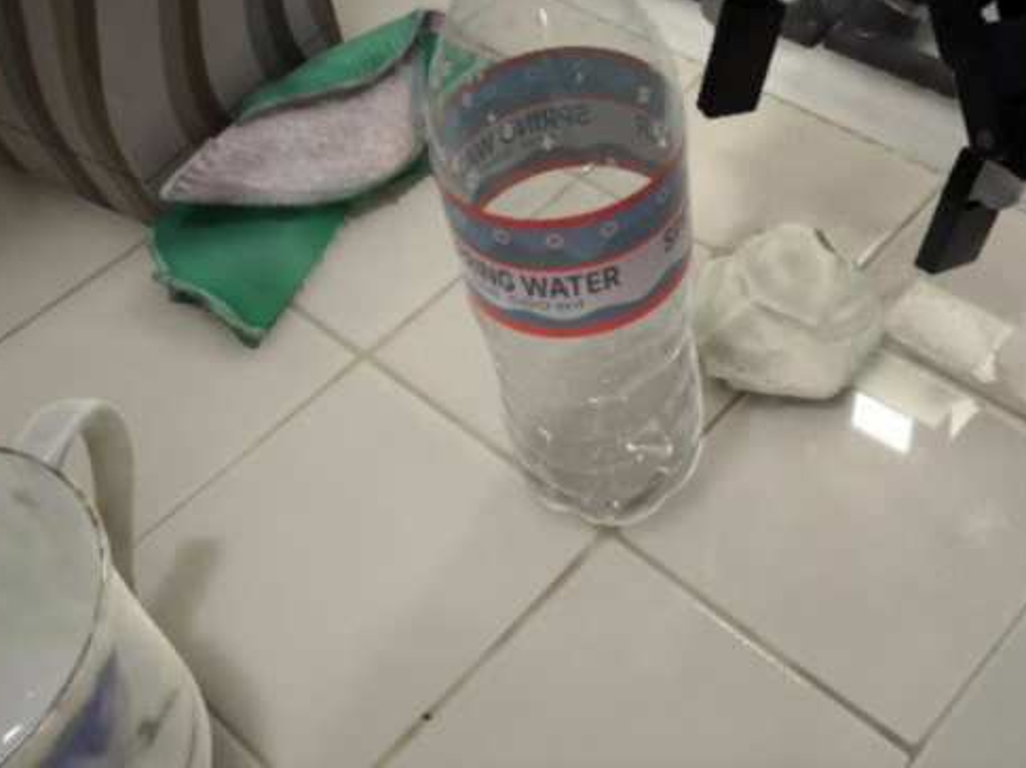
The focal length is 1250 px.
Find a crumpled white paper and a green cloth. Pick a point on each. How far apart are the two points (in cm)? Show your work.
Crumpled white paper: at (788, 277), depth ~ 39.4 cm
Green cloth: at (250, 264), depth ~ 44.8 cm
Offset in the image plane ~ 18.6 cm
Depth offset = 44.8 - 39.4 = 5.4 cm
Straight-line distance = sqrt(offset in the image plane**2 + depth offset**2) = sqrt(18.6**2 + 5.4**2) = 19.4 cm
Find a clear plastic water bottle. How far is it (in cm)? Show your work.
Pixel: (602, 167)
Edge pixels: (439, 197), (689, 184)
Size in the image = sqrt((689 - 439)**2 + (197 - 184)**2) = 250 px
Actual size ~ 5.8 cm
Distance = focal length * actual size / size in the image = 1250 * 5.8 / 250 = 29.0 cm
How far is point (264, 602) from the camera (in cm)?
36.7
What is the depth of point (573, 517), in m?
0.379
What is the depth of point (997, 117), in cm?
30.4
